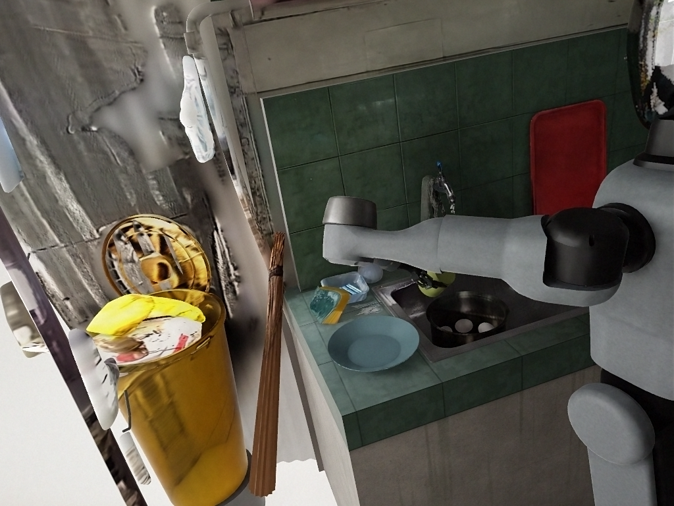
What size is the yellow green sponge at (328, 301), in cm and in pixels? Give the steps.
Real size: about 11.7 cm
Edges: (318, 322), (335, 288)
Apparent size = sqrt((335 - 318)^2 + (322 - 288)^2) = 38 px
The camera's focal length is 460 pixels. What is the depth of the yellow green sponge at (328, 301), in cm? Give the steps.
Depth = focal length * real size / apparent size = 460 * 11.7 / 38 = 141.6 cm
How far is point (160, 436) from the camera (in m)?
1.43
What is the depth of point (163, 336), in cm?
140.4
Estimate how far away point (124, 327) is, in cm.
143.6
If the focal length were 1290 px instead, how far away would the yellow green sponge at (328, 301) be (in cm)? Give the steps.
Depth = focal length * real size / apparent size = 1290 * 11.7 / 38 = 397.2 cm
